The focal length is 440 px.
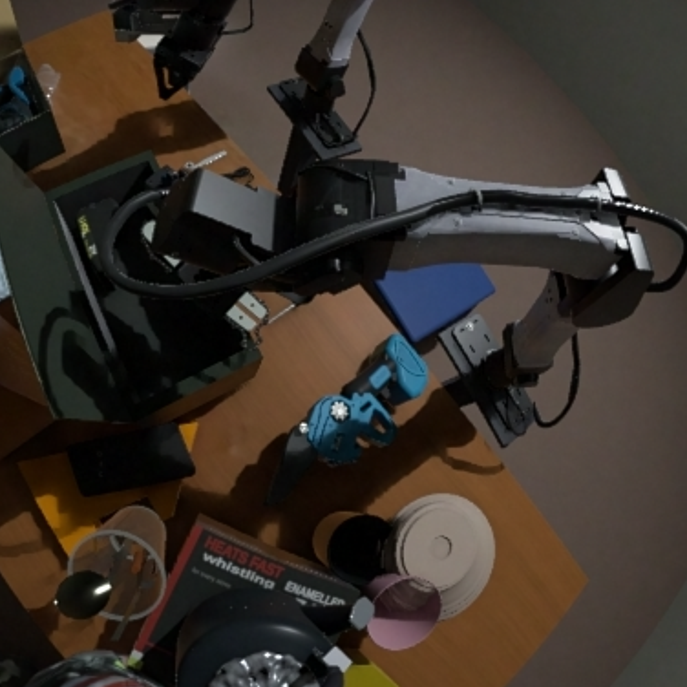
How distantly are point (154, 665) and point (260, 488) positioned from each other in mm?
282

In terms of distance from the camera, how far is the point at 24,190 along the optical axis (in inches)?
15.99

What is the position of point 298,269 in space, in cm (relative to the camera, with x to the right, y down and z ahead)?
(-3.0, -4.9, 28.9)

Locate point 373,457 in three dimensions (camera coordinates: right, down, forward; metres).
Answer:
(0.046, 0.170, 0.639)

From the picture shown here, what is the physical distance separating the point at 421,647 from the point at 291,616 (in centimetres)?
37.0

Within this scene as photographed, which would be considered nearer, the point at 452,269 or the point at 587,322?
the point at 587,322

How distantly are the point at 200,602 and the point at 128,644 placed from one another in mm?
212

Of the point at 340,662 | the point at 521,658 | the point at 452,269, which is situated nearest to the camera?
the point at 340,662

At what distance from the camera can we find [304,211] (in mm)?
279

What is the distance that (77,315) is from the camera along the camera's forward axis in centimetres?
43.1

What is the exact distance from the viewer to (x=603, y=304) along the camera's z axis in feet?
1.069

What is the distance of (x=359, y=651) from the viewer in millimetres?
534

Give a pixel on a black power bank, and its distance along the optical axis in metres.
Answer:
(154, 448), 0.511 metres

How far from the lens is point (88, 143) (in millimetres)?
647

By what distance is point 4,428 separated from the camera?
41.1cm

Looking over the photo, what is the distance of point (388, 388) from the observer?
635 millimetres

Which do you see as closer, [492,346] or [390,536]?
[390,536]

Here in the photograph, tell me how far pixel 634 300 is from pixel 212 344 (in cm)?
52.7
